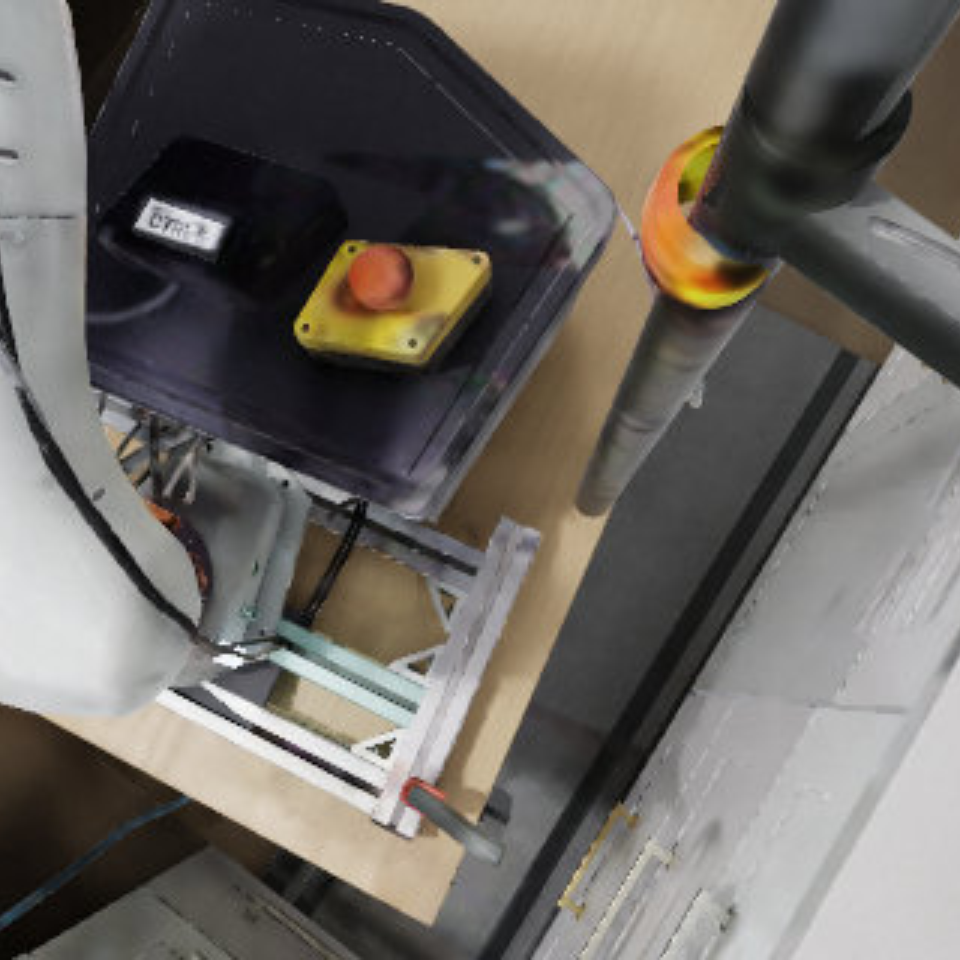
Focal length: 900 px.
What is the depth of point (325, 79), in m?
0.686
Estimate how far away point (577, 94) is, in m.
0.868
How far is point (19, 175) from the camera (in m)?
0.370
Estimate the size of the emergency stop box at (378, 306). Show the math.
Actual size ≈ 11.7 cm
Endpoints: (309, 300), (476, 315)
Size in the image = √((476 − 309)² + (315 − 300)²) = 168 px
